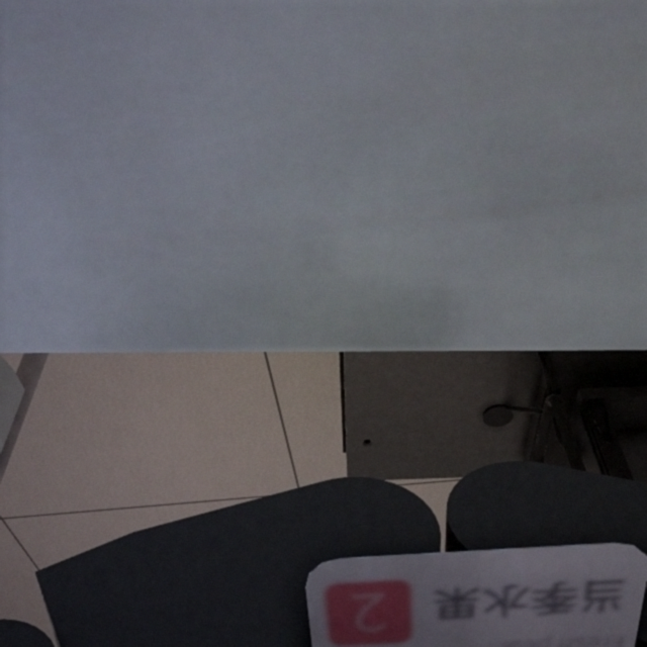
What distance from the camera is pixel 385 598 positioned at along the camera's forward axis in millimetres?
83

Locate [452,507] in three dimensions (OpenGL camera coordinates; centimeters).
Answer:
(1.9, -2.8, -11.3)

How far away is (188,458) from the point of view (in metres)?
1.38

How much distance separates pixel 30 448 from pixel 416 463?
87.6 centimetres

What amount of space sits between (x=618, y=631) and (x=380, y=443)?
63.3 centimetres

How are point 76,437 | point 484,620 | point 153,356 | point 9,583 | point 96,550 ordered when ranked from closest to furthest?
point 484,620 → point 96,550 → point 153,356 → point 76,437 → point 9,583

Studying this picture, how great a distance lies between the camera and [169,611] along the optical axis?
9.8 centimetres

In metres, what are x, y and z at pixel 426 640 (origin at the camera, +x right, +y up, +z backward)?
(0.012, -0.036, -0.086)

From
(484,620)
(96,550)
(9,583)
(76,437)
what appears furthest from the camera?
(9,583)

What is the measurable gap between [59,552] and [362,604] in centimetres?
166.3

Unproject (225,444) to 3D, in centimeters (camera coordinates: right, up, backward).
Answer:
(-17.5, -21.7, -135.0)

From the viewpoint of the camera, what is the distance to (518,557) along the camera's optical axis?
0.08 m

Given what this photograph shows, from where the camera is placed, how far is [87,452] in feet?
4.46

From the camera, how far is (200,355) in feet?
3.94

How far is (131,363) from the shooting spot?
1.21m

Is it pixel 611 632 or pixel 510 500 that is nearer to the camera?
pixel 611 632

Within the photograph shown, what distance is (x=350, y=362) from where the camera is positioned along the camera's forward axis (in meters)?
0.64

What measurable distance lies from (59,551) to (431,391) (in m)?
1.20

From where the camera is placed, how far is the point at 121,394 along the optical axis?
1260mm

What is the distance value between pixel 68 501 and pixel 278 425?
18.64 inches

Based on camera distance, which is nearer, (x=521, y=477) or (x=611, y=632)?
(x=611, y=632)

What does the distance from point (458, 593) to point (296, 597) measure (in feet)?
0.08

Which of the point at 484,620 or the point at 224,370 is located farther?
the point at 224,370
